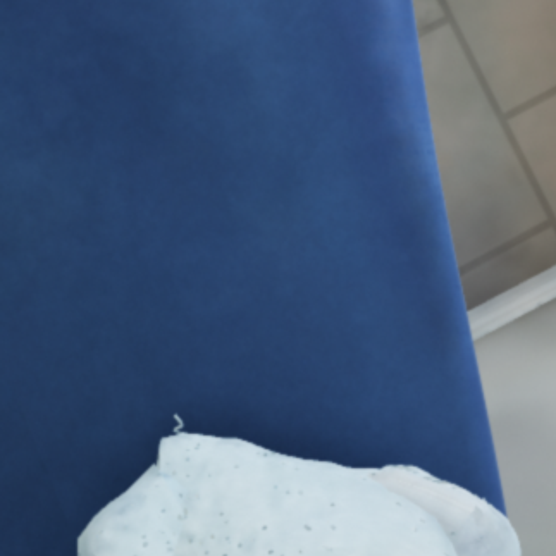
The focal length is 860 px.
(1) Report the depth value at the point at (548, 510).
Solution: About 26.9 inches.
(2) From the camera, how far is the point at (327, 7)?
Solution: About 9.4 inches.
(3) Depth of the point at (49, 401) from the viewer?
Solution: About 9.3 inches.
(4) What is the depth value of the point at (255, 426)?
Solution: About 9.6 inches.
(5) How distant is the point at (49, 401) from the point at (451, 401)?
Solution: About 4.3 inches.
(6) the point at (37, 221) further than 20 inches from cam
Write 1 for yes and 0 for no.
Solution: 0
